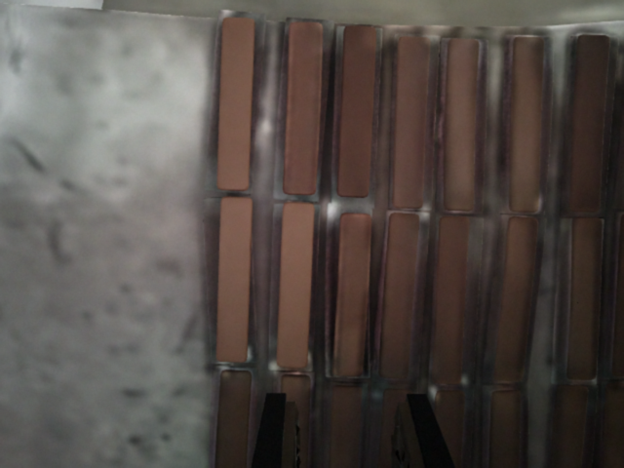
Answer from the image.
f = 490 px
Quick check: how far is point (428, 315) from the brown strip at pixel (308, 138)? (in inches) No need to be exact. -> 3 inches
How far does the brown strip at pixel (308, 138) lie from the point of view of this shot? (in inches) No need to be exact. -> 7 inches
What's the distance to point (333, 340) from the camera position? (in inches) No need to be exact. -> 8 inches
